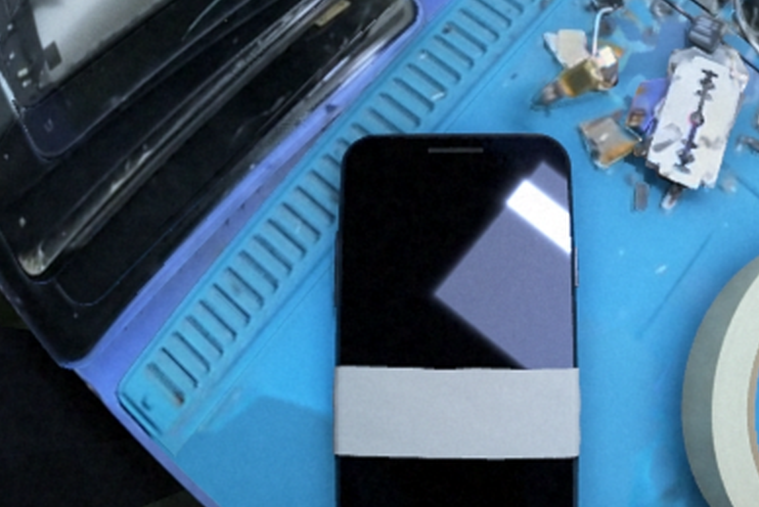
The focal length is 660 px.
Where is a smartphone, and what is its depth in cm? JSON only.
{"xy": [443, 284], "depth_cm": 18.2}
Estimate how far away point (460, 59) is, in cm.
20.4
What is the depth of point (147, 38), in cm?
18.8
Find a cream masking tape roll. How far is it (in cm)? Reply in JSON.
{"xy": [716, 423], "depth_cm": 15.6}
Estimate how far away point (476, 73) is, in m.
0.202
